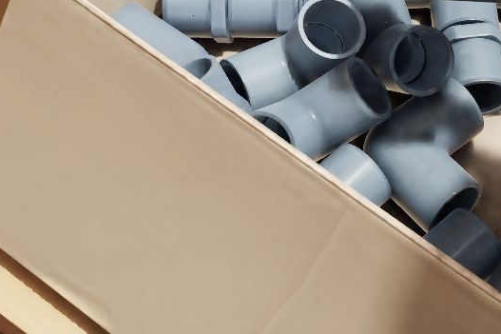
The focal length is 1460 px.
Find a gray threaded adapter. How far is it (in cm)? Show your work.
Location: (199, 7)
Edges: (162, 4), (228, 4)
Size in pixels = 228 - 162 = 66 px
Physical size ≈ 2.6 cm
Distance = focal length × physical size / size in pixels = 1460 × 2.6 / 66 = 57.5 cm
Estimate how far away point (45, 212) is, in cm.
51.3
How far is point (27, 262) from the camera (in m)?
0.522
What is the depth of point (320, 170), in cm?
44.2
